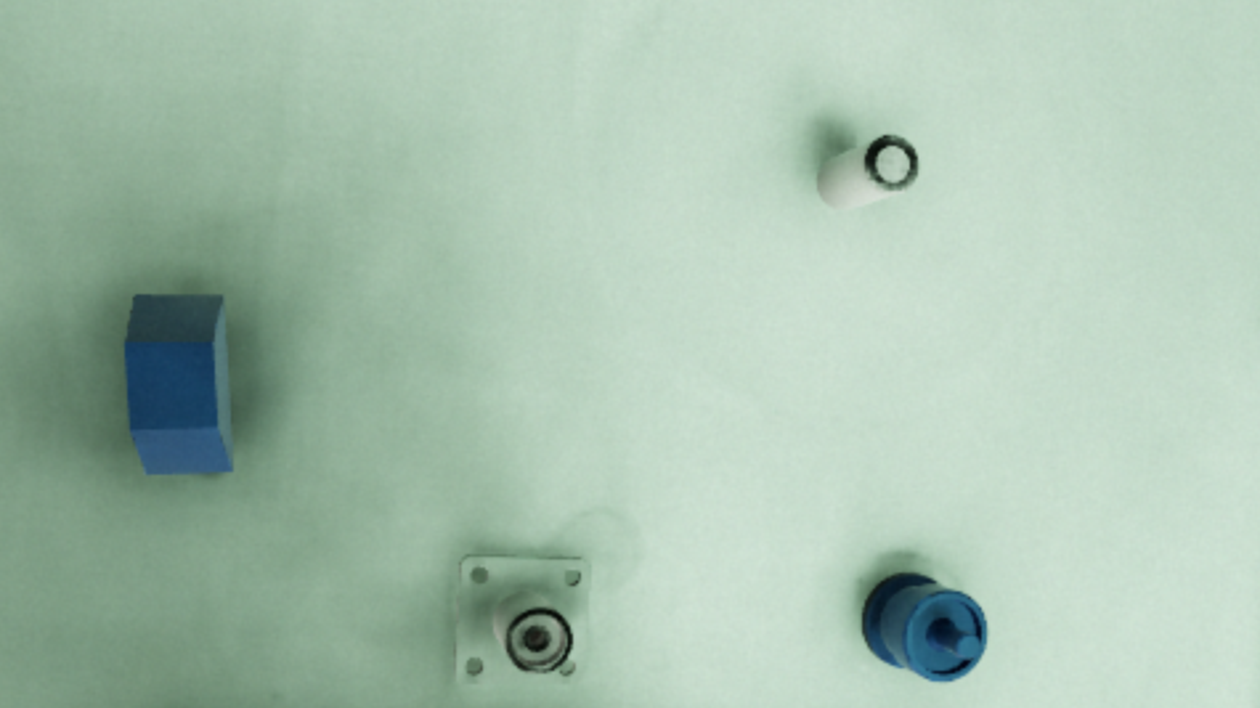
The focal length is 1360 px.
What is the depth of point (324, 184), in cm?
17.2
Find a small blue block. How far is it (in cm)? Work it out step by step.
Location: (171, 327)
Opposite edges: (172, 294), (182, 474)
Apparent span = √((182 - 172)² + (474 - 294)²) = 180 px
Physical span ≈ 2.1 cm
Distance from the camera = focal length × physical span / apparent span = 1360 × 2.1 / 180 = 15.9 cm
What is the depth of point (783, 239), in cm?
19.3
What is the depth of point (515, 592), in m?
0.183
